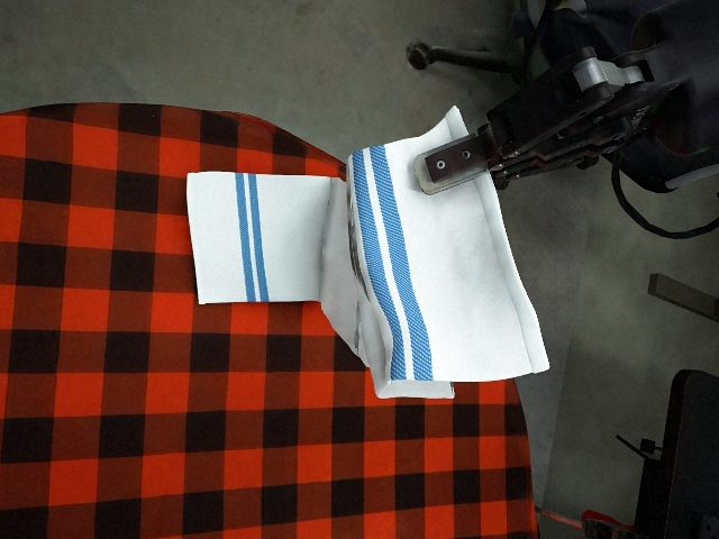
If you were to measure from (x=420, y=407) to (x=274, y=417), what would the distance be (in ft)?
0.603

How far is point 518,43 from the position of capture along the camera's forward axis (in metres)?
1.816

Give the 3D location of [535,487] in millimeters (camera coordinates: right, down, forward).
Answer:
(508, 632, 1692)

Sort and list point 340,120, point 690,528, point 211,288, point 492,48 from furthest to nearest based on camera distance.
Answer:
point 492,48 → point 340,120 → point 690,528 → point 211,288

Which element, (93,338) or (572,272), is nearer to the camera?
(93,338)

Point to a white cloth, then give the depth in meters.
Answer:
[410, 327], 0.308 meters

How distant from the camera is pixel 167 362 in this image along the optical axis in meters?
0.597

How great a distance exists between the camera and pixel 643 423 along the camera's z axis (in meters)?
1.896

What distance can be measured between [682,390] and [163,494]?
0.587m

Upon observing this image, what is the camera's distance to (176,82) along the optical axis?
1.365 metres

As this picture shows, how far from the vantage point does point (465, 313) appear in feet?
1.026

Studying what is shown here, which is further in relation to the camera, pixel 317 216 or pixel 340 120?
pixel 340 120

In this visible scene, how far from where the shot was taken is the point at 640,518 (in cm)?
126.9

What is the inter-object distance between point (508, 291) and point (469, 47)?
1606 millimetres

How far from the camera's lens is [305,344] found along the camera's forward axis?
660 mm

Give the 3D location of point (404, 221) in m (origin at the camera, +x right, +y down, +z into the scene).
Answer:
(0.026, -0.027, 0.332)

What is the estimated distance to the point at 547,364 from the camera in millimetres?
300

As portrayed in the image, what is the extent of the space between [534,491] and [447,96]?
3.831ft
